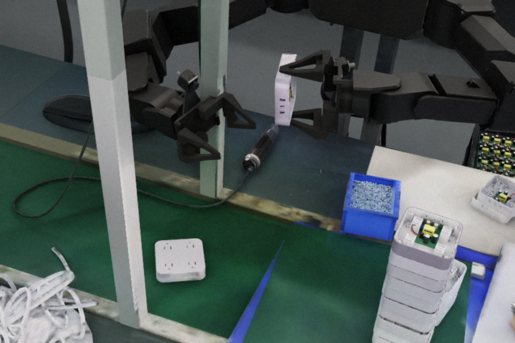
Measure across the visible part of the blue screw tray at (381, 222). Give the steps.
Real span ≈ 11.5 cm
Edges: (344, 201), (398, 211)
Span in the image = √((398 − 344)² + (211 − 201)²) = 55 px
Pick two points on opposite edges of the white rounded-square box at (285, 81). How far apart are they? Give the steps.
Real span ≈ 12.0 cm
Edges: (284, 125), (286, 53)
Span in the image = √((286 − 284)² + (125 − 53)²) = 72 px
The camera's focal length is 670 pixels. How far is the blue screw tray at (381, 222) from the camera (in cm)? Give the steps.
Depth = focal length × real span / span in the image = 670 × 11.5 / 55 = 140.1 cm
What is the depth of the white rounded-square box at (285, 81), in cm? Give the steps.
Depth = focal length × real span / span in the image = 670 × 12.0 / 72 = 111.7 cm
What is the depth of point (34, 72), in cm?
177.5
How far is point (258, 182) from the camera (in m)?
1.531
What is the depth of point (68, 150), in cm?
154.6
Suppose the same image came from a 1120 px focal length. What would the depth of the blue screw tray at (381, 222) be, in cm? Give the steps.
Depth = focal length × real span / span in the image = 1120 × 11.5 / 55 = 234.2 cm
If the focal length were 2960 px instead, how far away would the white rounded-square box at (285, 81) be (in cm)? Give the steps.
Depth = focal length × real span / span in the image = 2960 × 12.0 / 72 = 493.3 cm
